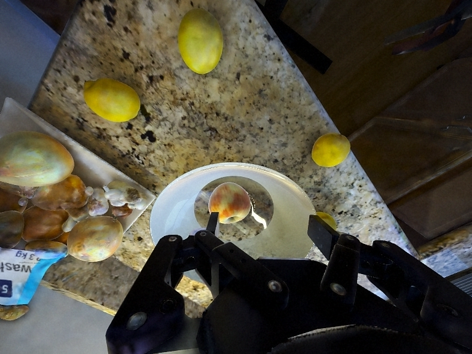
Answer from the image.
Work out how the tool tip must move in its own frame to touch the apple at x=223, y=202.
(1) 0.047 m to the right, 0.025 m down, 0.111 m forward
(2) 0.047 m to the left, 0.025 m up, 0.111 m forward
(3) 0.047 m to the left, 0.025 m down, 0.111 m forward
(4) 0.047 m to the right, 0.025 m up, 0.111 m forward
3
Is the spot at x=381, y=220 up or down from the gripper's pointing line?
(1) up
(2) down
2
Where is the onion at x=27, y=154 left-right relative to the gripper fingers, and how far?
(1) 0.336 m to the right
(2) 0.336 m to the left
2
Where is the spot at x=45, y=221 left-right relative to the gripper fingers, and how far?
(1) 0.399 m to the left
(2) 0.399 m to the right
1
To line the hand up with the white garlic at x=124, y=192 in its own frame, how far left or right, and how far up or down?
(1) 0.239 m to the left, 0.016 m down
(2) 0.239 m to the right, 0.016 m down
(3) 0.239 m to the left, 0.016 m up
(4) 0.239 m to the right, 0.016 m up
1
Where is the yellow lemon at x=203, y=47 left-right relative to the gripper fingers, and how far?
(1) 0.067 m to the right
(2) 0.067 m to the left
2
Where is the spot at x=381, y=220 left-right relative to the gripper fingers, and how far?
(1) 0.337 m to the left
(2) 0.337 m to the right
2
